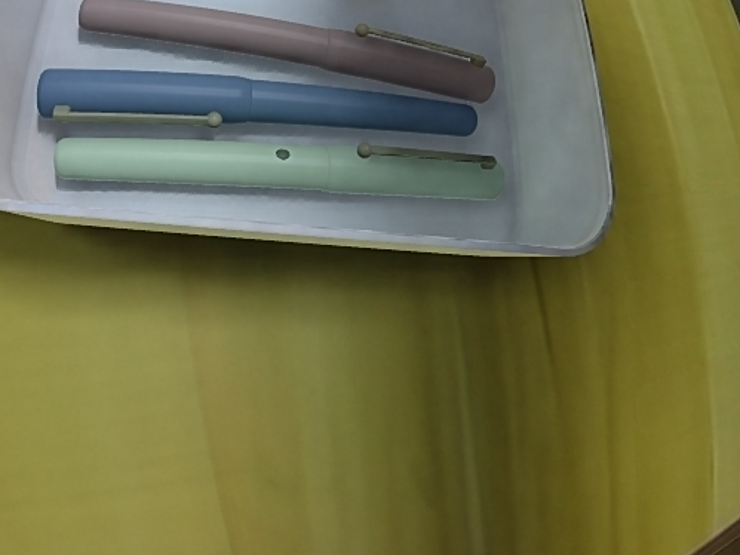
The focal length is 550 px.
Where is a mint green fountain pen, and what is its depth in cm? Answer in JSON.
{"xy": [264, 169], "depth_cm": 15.2}
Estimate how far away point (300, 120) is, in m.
0.162
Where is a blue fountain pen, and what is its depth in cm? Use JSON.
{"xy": [275, 95], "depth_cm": 15.5}
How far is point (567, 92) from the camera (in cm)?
17.2
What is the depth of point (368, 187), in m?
0.165
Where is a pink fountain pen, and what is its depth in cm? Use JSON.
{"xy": [272, 36], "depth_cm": 15.9}
